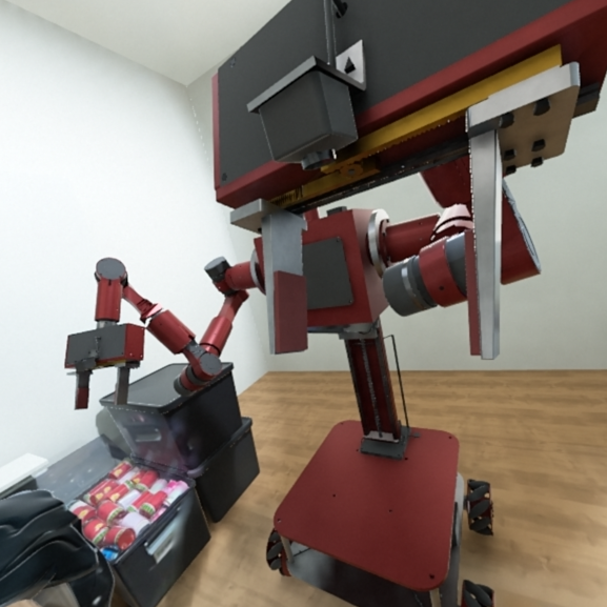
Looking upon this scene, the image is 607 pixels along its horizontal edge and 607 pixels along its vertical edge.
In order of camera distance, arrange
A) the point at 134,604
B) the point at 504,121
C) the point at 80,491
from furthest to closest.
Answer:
the point at 80,491
the point at 134,604
the point at 504,121

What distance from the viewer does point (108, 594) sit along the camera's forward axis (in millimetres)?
740

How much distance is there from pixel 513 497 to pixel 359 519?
0.773 m

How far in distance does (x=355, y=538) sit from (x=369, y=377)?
493 millimetres

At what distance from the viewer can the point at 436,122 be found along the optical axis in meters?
0.099

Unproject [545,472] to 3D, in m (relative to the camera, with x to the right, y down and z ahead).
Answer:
(1.075, 0.755, 1.174)

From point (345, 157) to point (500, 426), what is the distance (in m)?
1.916

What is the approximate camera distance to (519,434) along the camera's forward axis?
1417 mm

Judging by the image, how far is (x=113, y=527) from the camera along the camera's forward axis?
1044mm

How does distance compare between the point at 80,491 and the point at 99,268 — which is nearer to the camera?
the point at 99,268

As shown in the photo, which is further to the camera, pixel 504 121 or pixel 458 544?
pixel 458 544

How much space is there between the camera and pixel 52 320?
1.397 metres

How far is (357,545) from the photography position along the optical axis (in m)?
0.750

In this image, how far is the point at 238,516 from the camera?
135.1cm

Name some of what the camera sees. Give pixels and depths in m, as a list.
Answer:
- red wrapped tube (154, 506): 1.096 m

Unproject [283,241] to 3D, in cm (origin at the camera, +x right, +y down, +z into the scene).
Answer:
(-1.0, -3.2, 15.6)

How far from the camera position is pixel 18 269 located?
4.363ft

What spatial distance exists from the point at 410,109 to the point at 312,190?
55 millimetres
